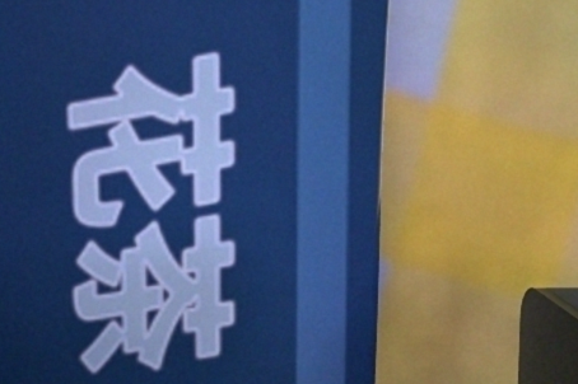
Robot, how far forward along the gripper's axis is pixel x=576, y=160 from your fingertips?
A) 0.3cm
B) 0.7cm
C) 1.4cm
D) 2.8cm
D) 2.8cm
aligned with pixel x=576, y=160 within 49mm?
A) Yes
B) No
B) No
